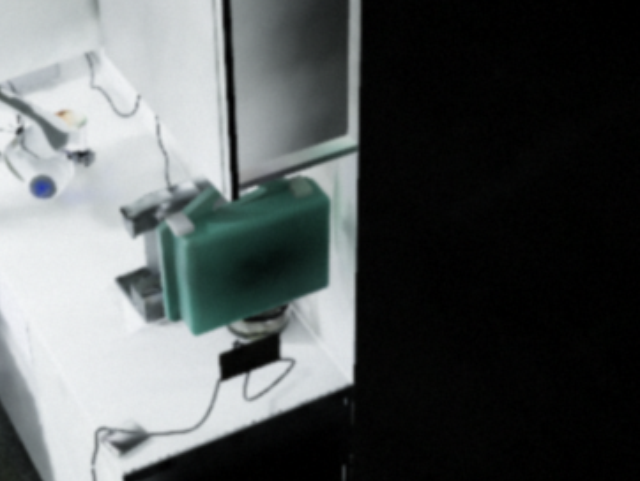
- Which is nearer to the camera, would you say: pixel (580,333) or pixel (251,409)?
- Pixel (251,409).
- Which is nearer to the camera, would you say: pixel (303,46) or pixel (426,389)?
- Pixel (303,46).
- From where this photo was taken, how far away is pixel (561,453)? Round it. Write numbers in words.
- Four hundred forty-seven centimetres.
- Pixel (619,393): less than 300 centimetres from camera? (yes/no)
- No.
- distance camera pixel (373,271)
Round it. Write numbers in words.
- Five hundred eleven centimetres.
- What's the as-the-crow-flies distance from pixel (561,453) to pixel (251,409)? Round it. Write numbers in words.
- One hundred forty-three centimetres.
